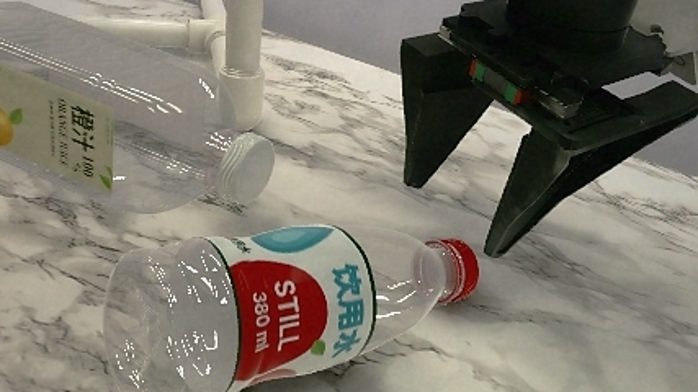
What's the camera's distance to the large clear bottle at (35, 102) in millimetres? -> The camera is 364 mm from the large clear bottle at (35, 102).
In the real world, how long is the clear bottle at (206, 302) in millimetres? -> Looks like 164 mm.
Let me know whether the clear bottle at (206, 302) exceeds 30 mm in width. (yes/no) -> Yes
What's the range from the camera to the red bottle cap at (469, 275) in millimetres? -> Its depth is about 332 mm.
